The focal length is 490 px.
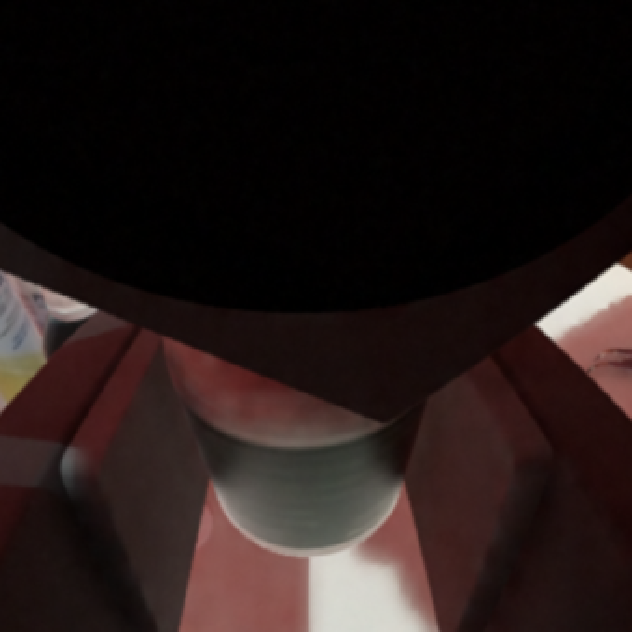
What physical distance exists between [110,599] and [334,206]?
0.116 feet

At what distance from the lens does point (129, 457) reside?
0.04 m

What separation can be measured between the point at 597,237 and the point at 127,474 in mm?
34

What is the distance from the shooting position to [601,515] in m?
0.02

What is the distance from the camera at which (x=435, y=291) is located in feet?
0.08

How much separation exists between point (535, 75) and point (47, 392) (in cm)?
3.9

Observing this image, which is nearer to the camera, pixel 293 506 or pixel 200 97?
pixel 200 97

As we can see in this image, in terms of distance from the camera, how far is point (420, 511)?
0.06 meters

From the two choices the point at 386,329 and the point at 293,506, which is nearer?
the point at 386,329

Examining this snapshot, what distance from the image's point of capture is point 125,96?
0.71 inches

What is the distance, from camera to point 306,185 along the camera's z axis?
2.2cm

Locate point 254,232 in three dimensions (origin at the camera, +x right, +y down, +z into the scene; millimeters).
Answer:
(-3, -4, 24)

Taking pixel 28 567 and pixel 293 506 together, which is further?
pixel 293 506

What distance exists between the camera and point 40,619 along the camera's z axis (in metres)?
0.02

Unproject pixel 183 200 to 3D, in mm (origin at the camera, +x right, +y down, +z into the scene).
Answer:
(-6, -5, 22)

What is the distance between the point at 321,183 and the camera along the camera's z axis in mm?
22

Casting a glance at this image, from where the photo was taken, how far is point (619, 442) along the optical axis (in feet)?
0.09

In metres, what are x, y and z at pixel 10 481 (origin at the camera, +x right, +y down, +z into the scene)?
(-0.019, 0.010, 0.025)
